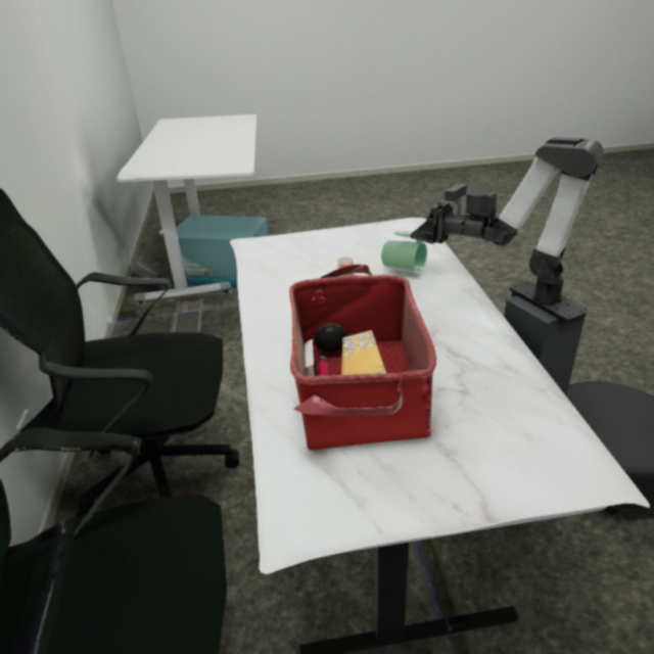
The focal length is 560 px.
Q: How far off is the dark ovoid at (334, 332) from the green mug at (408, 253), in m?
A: 0.43
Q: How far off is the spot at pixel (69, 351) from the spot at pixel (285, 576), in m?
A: 0.93
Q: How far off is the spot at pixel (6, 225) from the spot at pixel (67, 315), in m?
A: 0.30
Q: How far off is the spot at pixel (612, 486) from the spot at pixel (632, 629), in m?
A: 0.79
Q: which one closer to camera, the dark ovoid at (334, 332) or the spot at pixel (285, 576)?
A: dark ovoid at (334, 332)
